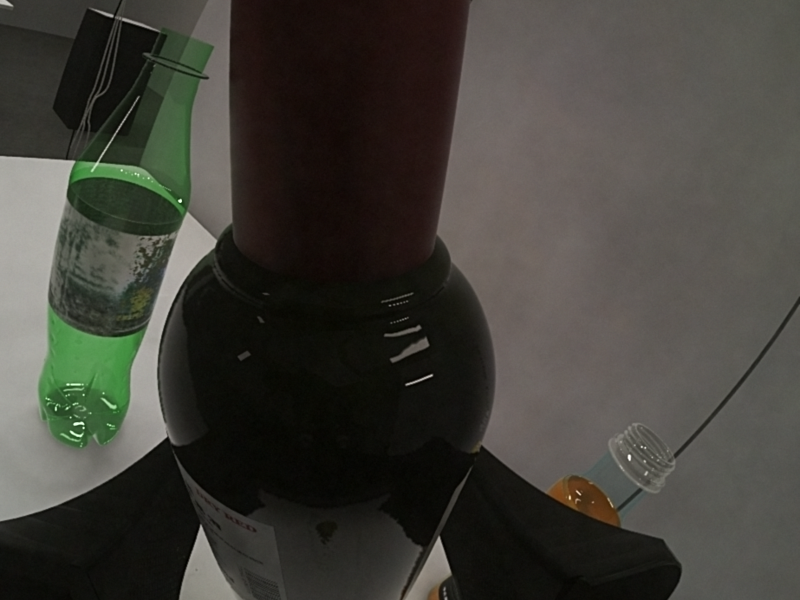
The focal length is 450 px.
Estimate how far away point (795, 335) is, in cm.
24.5
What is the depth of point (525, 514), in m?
0.07
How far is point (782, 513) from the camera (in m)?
0.25
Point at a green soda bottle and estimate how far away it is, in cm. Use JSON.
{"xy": [110, 183], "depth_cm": 16.4}
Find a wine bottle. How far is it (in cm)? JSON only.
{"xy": [319, 511], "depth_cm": 5.5}
